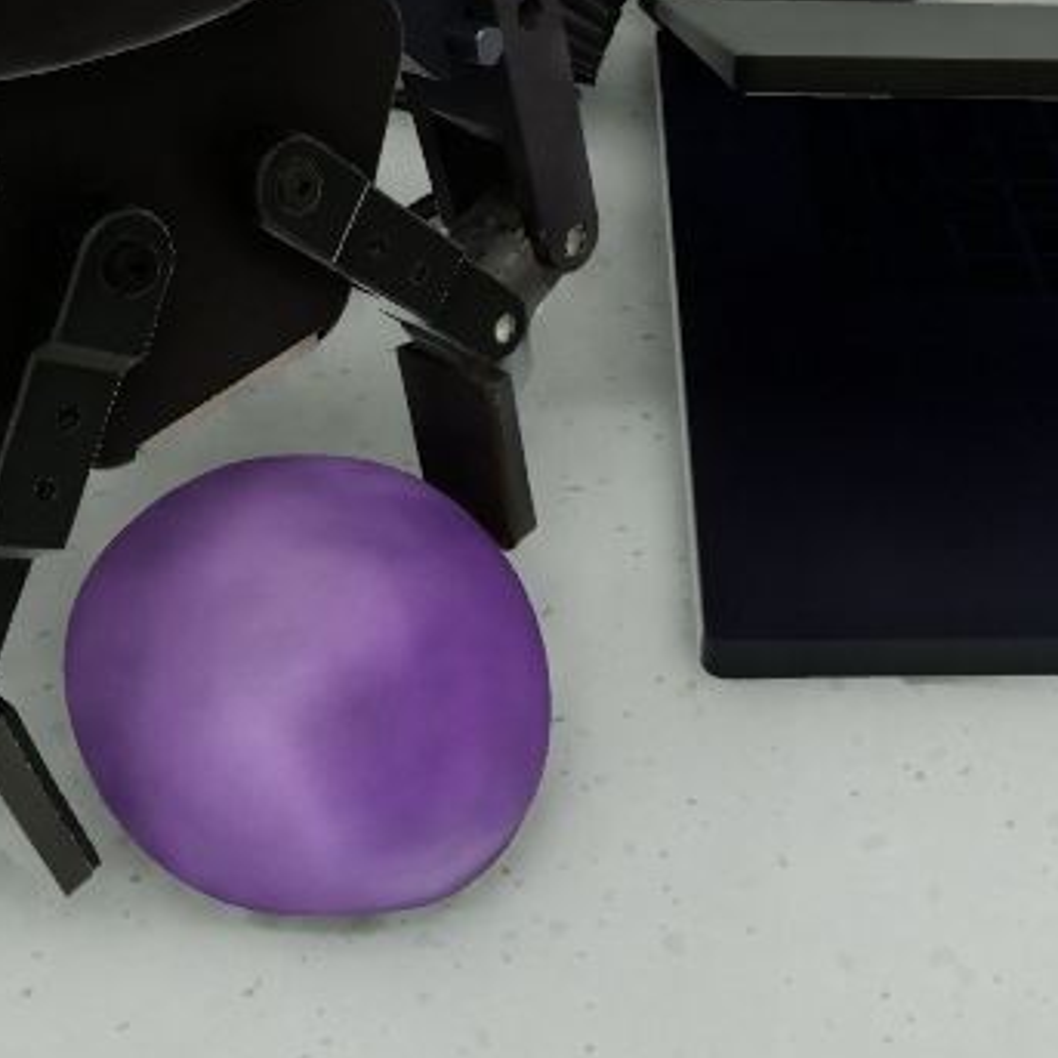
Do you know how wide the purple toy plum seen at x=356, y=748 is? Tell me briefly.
roughly 76 mm

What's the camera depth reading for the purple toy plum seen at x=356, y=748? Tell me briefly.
About 204 mm.

